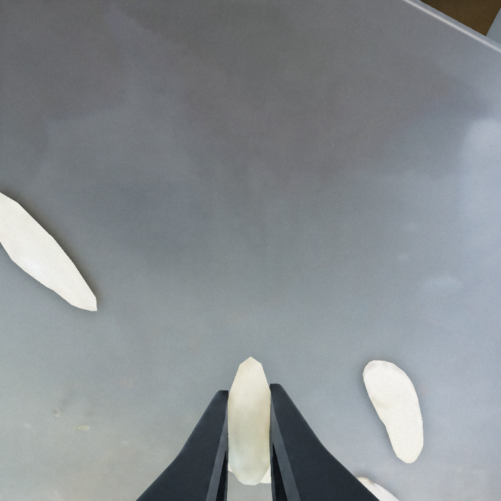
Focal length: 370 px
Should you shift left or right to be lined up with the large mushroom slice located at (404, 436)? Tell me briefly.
right

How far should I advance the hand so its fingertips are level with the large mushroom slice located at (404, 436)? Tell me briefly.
56 mm from the fingertips.

